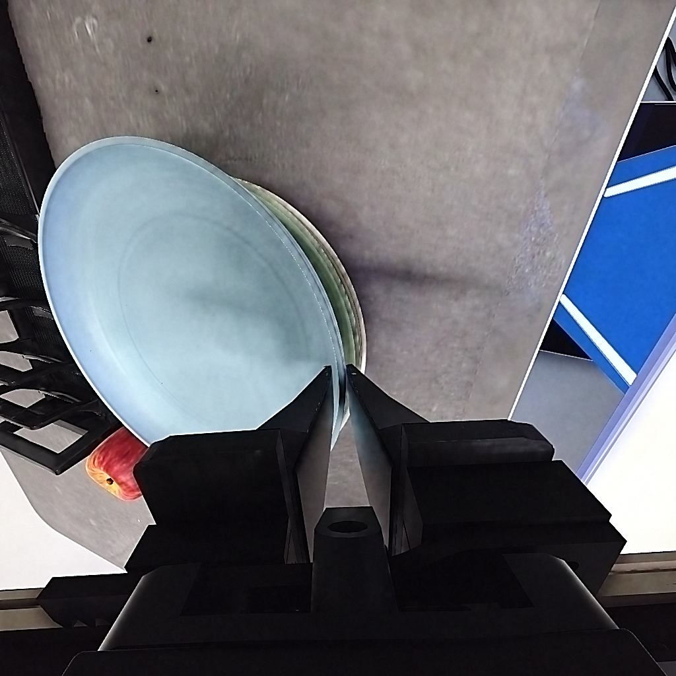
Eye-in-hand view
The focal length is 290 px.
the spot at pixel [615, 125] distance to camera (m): 0.122
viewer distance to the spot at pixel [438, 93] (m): 0.137
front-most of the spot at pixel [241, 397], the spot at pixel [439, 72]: spot at pixel [439, 72]
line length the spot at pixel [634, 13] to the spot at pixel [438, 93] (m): 0.070
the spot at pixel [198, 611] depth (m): 0.034
